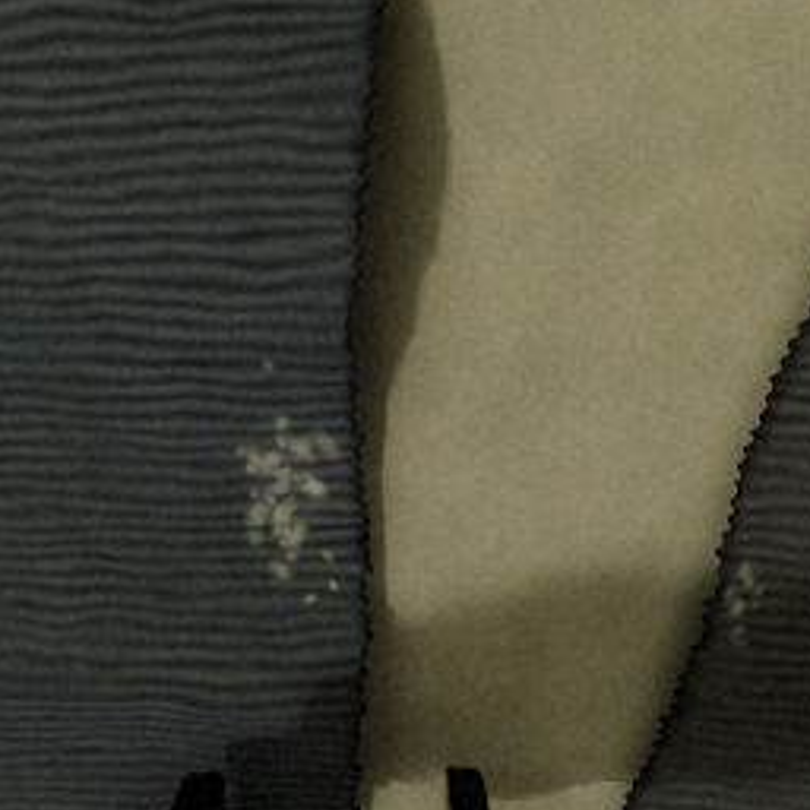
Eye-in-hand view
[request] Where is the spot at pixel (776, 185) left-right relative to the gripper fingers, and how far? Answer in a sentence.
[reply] The off-center distance of the spot at pixel (776, 185) from the gripper centerline is 7.1 centimeters right.
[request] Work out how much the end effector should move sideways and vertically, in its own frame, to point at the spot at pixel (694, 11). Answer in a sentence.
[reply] The alignment correction needed for the spot at pixel (694, 11) in the gripper's frame is 5.5 centimeters right and 13.3 centimeters up.
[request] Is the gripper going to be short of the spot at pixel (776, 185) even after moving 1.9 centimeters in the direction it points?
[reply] no
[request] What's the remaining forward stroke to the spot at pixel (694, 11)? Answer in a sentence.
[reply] The spot at pixel (694, 11) lies ahead of the gripper tips, along the gripper axis, by 0.8 centimeters.
